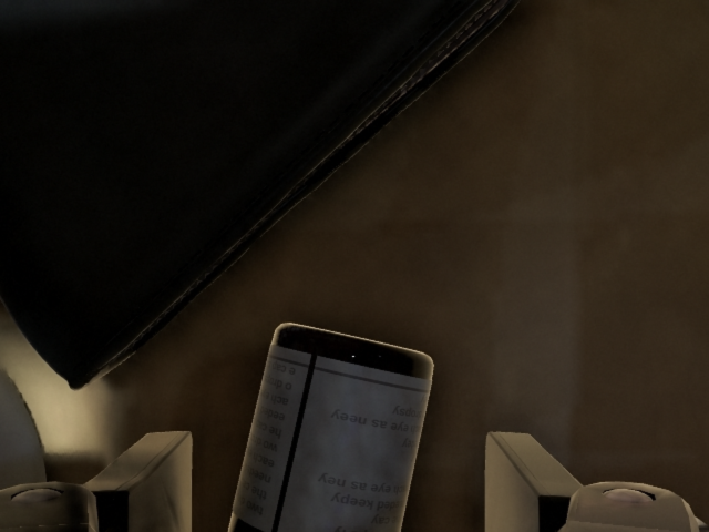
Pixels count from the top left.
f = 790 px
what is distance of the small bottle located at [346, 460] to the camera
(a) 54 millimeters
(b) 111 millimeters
(b) 111 millimeters
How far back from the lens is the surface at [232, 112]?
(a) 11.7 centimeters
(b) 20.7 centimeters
(a) 11.7 centimeters
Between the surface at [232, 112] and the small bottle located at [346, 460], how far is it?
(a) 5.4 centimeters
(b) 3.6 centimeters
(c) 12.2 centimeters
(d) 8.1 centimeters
(a) 5.4 centimeters
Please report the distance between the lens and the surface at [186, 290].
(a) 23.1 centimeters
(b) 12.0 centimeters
(b) 12.0 centimeters
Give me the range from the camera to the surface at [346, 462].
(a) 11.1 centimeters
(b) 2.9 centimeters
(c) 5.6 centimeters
(a) 11.1 centimeters
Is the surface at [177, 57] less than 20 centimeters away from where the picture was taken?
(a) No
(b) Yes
(b) Yes
